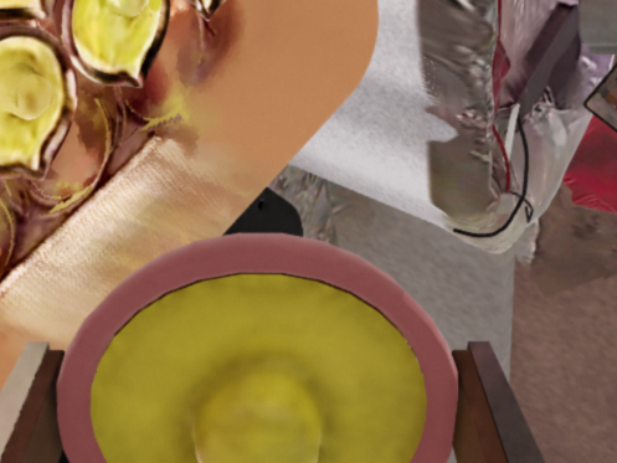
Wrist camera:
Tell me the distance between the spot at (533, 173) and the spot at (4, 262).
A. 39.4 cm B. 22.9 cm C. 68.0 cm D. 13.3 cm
C
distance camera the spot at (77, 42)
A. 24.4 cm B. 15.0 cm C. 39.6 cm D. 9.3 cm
C
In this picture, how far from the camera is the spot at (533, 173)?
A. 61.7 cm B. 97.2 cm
B
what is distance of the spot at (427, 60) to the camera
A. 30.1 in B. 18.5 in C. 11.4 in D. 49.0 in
A
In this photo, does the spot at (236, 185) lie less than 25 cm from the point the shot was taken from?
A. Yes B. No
B
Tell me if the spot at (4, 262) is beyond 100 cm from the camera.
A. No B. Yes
A
